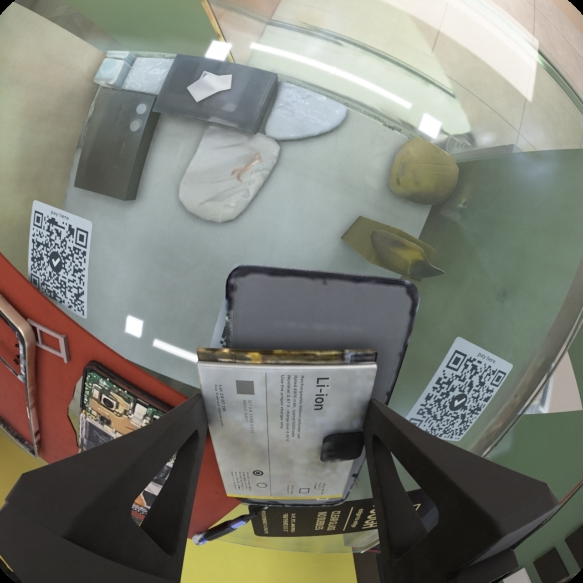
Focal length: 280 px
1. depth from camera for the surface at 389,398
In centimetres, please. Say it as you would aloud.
twelve centimetres
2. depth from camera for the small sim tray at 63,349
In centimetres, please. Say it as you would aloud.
eleven centimetres
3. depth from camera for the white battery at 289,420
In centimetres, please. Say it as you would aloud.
ten centimetres
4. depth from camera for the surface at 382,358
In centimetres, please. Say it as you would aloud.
eleven centimetres
